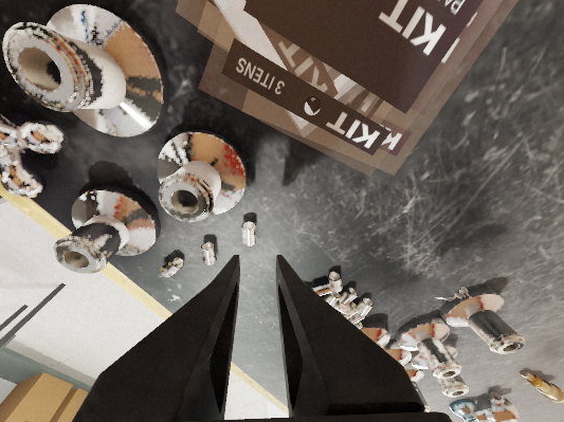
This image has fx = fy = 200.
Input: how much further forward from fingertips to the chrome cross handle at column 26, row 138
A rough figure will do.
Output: 2 cm
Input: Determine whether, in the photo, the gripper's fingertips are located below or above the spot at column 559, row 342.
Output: above
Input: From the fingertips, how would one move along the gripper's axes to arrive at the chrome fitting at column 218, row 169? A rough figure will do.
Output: left 2 cm; up 5 cm; forward 3 cm
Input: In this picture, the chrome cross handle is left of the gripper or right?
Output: left
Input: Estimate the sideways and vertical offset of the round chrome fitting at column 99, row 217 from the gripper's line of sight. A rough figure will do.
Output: left 10 cm; up 2 cm
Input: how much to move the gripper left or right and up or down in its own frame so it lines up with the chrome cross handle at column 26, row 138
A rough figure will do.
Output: left 11 cm; up 7 cm
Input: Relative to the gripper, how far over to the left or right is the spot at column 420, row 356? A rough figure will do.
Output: right 20 cm
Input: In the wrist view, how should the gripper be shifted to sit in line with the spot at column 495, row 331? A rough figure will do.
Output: right 22 cm; down 10 cm
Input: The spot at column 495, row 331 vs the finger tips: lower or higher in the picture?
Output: lower
